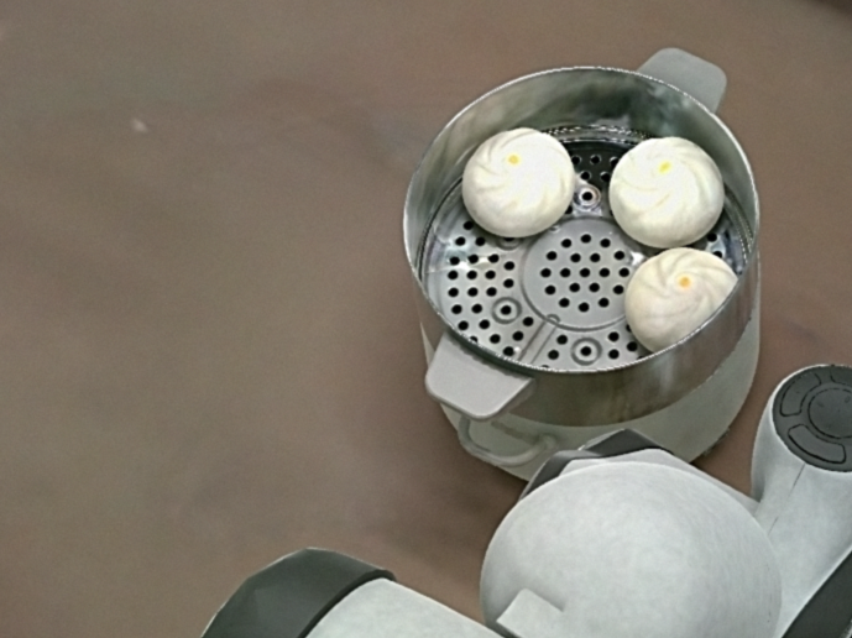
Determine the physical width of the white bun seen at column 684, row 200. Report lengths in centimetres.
8 cm
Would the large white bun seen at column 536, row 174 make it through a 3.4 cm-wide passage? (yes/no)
no
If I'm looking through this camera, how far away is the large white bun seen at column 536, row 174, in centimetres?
139 cm
